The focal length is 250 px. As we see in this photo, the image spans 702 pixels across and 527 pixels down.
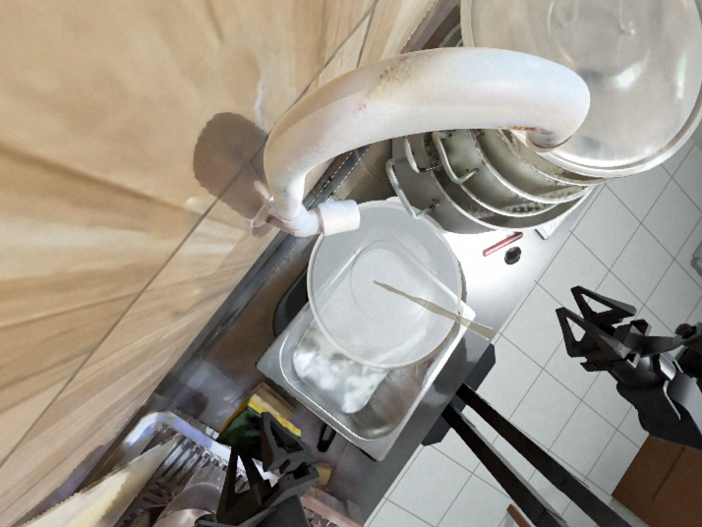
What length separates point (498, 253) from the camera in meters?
0.625

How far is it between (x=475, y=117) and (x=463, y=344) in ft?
2.075

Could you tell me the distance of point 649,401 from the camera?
0.367 metres

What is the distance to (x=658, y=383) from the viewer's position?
36.0 cm

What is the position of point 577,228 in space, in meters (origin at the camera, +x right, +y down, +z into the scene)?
(1.450, -0.224, 1.653)

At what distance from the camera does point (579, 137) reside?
0.335 m

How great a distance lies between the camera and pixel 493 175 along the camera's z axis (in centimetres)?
37.5

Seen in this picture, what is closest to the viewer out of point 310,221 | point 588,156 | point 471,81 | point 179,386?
point 471,81

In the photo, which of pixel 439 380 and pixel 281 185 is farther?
pixel 439 380

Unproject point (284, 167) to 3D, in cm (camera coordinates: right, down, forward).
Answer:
(-2.8, -4.0, 10.7)

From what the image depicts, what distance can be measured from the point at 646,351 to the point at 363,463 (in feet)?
1.847

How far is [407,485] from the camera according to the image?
1520 millimetres

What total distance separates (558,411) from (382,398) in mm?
1913

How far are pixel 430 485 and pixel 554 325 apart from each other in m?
1.265

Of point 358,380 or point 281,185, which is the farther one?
point 358,380

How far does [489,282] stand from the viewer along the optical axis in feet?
2.047

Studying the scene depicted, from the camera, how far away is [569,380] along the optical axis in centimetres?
170.0

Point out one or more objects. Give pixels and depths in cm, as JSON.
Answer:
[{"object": "white cylindrical fitting", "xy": [346, 218], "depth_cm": 28.5}, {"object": "white tap spout", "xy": [480, 75], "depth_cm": 7.5}]
